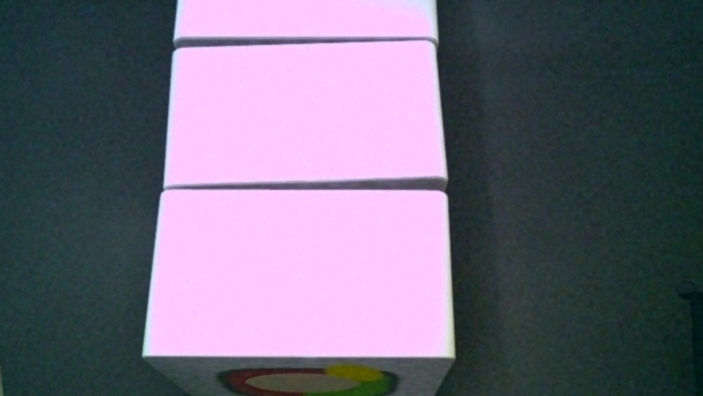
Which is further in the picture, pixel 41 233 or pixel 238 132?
pixel 41 233

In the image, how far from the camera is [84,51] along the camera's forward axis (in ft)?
0.498

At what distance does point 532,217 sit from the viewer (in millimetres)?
138

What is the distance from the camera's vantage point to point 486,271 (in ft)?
0.438

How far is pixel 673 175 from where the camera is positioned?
0.462 feet

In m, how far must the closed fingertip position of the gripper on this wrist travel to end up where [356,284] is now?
0.016

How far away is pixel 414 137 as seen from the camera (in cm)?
10.1

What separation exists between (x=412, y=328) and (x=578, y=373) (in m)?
0.049

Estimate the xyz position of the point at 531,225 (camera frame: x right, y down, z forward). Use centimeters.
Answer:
(3.2, 0.5, 13.7)

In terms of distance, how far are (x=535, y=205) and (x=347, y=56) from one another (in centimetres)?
5.1

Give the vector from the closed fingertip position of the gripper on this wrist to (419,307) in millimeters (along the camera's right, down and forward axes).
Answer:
(10, 3, 14)

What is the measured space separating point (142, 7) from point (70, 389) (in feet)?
0.249

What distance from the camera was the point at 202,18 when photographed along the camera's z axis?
10.8cm

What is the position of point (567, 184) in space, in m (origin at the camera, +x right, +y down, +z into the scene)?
(0.039, -0.002, 0.140)

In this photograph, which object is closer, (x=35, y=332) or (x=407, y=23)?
(x=407, y=23)

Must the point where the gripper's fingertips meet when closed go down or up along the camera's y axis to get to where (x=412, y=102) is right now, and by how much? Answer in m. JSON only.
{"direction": "up", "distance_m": 0.023}

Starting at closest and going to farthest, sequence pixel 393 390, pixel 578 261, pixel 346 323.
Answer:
pixel 346 323, pixel 393 390, pixel 578 261

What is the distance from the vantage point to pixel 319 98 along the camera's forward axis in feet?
0.339

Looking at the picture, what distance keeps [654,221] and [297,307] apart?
0.250 ft

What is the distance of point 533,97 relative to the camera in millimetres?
147

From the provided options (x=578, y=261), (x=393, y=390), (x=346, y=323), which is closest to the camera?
(x=346, y=323)

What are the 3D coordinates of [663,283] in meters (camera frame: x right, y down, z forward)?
(0.054, 0.015, 0.133)

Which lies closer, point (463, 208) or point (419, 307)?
point (419, 307)

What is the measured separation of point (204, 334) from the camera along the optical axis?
0.091m

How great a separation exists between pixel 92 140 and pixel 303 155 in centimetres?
6.1

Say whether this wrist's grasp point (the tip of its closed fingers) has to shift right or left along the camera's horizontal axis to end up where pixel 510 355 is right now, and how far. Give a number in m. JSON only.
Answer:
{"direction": "right", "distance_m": 0.028}
